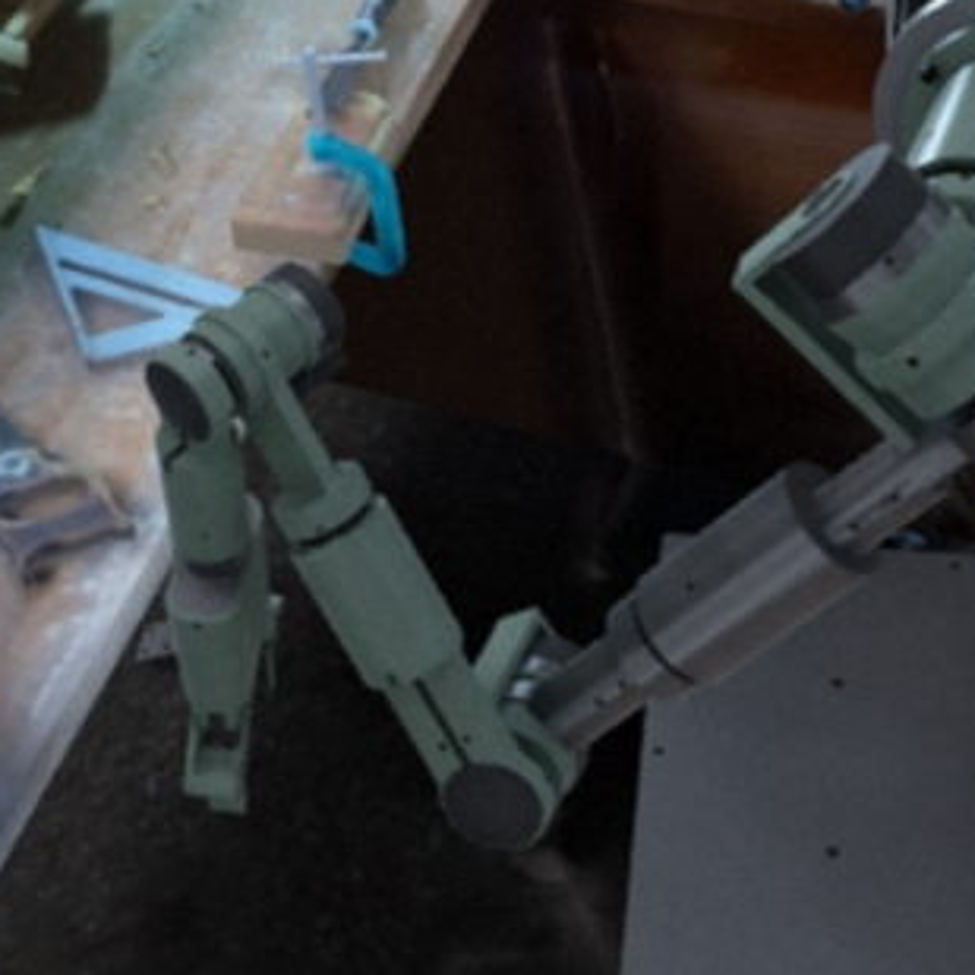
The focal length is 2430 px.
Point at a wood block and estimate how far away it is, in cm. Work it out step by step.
Position in the image: (317, 228)
Edge pixels: (259, 168), (362, 226)
Apparent size = sqrt((362 - 259)^2 + (226 - 168)^2) = 118 px
True size ≈ 10.8 cm
Distance from the camera = focal length * true size / apparent size = 2430 * 10.8 / 118 = 222.4 cm
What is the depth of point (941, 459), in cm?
125.8
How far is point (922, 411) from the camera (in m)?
1.235
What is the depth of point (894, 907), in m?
2.144
